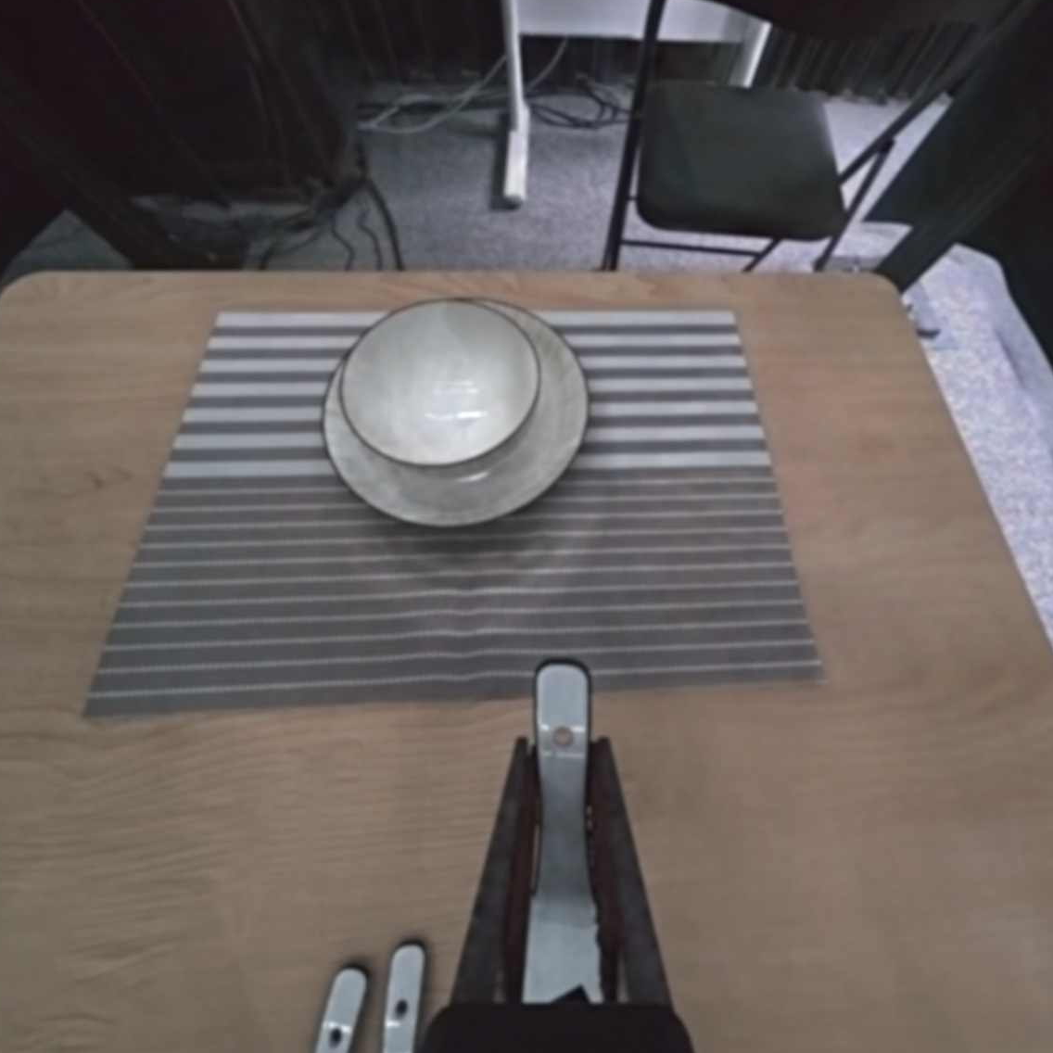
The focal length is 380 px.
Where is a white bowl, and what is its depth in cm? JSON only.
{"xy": [445, 401], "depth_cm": 27.5}
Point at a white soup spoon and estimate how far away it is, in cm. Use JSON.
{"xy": [347, 1017], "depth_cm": 17.6}
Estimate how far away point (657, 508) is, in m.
0.273
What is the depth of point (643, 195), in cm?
62.2
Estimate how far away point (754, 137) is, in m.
0.682
